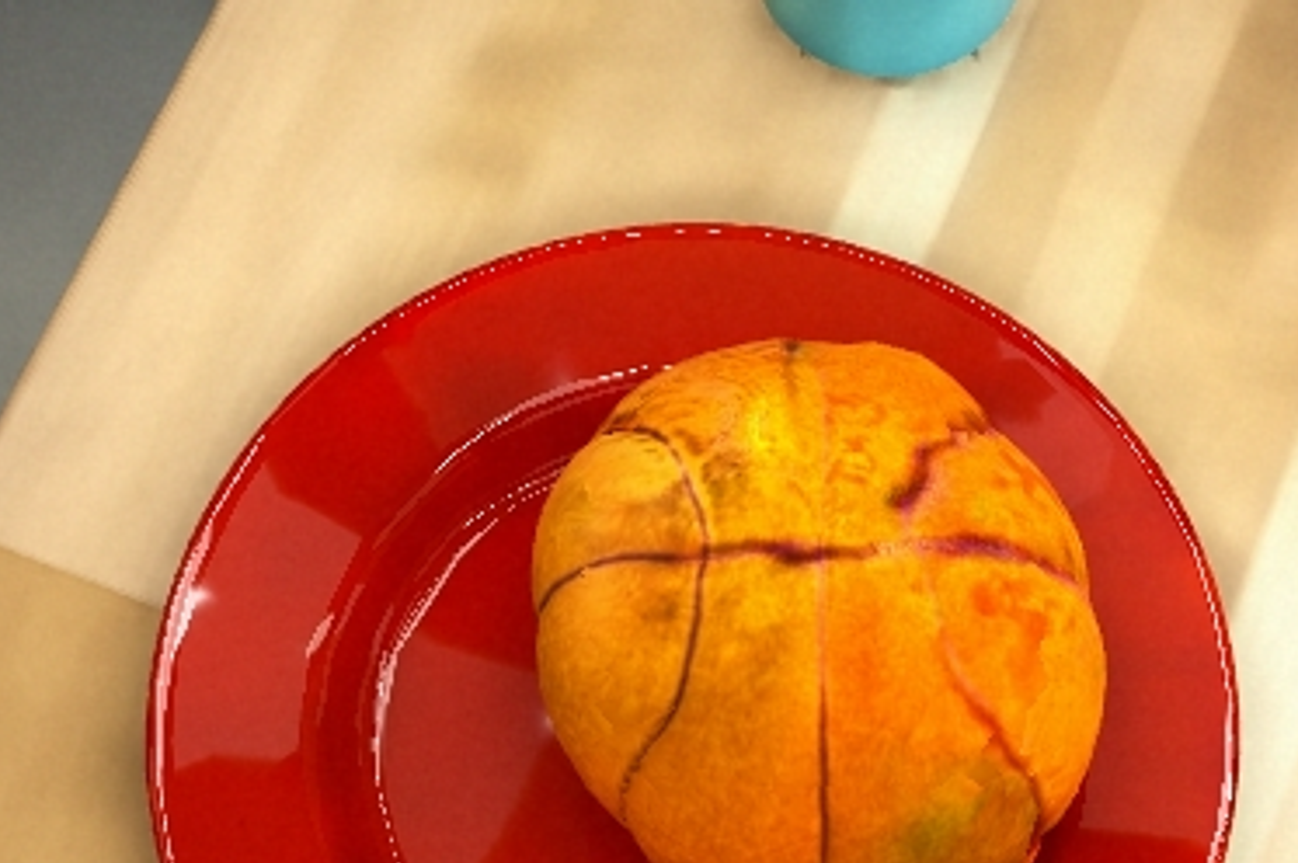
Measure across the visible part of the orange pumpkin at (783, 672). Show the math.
Physical size ≈ 12.1 cm
Endpoints: (619, 822), (1022, 456)
Size in the image = √((1022 − 619)² + (822 − 456)²) = 544 px
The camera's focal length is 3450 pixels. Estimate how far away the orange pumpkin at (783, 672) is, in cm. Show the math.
Depth = focal length × physical size ÷ size in the image = 3450 × 12.1 ÷ 544 = 76.7 cm
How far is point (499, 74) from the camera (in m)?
0.91
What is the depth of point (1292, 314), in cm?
87.6
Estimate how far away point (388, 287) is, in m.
0.88
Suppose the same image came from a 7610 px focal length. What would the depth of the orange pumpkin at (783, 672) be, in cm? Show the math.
Depth = focal length × physical size ÷ size in the image = 7610 × 12.1 ÷ 544 = 169.3 cm
